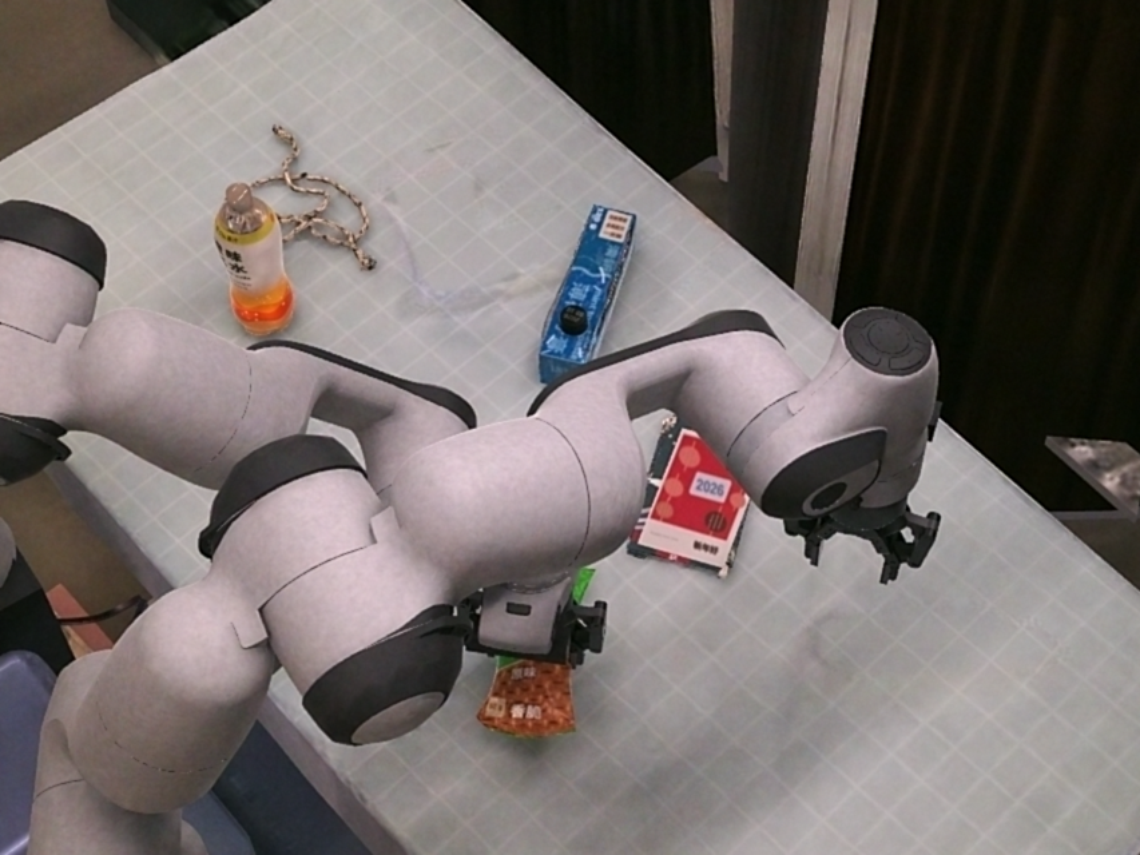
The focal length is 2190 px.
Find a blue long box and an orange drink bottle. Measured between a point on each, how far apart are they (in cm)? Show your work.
Blue long box: at (600, 254), depth ~ 233.7 cm
Orange drink bottle: at (250, 247), depth ~ 220.6 cm
Offset across the image ~ 34.8 cm
Depth offset = 233.7 - 220.6 = 13.1 cm
Total distance = sqrt(offset across the image**2 + depth offset**2) = sqrt(34.8**2 + 13.1**2) = 37.2 cm
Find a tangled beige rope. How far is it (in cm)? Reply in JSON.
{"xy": [304, 225], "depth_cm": 237.8}
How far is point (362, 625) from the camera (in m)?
1.413
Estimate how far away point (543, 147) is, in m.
2.483
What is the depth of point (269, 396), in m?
1.661
